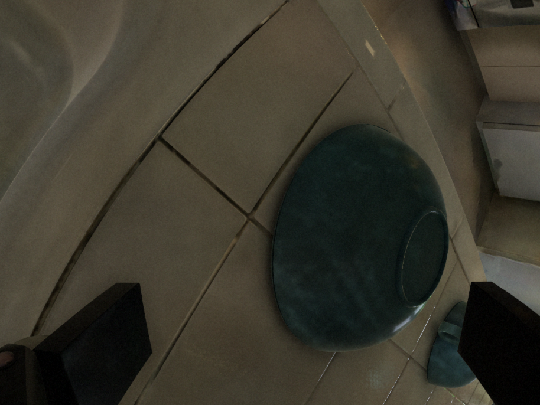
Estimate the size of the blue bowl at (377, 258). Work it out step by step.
Physical span ≈ 12.7 cm
Opposite edges: (339, 351), (383, 128)
Span in pixels = sqrt((383 - 339)^2 + (351 - 128)^2) = 227 px
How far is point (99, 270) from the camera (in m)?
0.118
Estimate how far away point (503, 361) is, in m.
0.065
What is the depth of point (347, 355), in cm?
23.5
